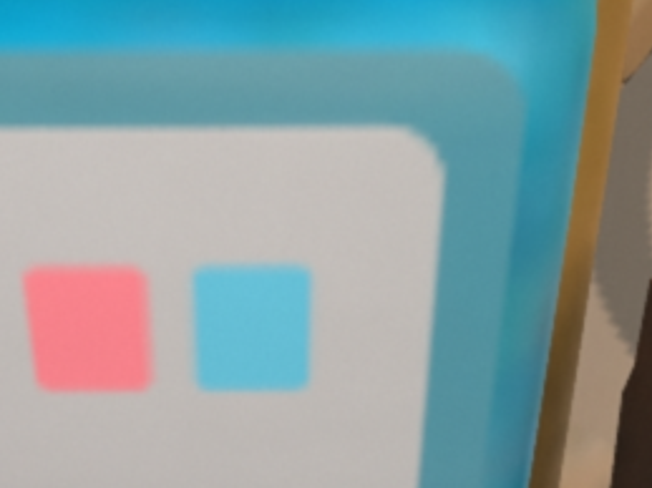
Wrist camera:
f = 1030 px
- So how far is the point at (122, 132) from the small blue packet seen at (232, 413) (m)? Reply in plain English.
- The 3D distance between the point at (122, 132) and the small blue packet seen at (232, 413) comes to 0.023 m.
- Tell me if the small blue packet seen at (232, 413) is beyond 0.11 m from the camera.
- no
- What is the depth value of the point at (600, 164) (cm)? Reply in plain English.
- The point at (600, 164) has a depth from the camera of 9.4 cm.
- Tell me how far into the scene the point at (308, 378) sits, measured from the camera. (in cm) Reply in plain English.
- The depth of the point at (308, 378) is 7.2 cm.
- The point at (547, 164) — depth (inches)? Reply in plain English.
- In camera coordinates, the point at (547, 164) has a depth of 2.6 in.
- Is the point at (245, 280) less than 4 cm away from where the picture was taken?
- no
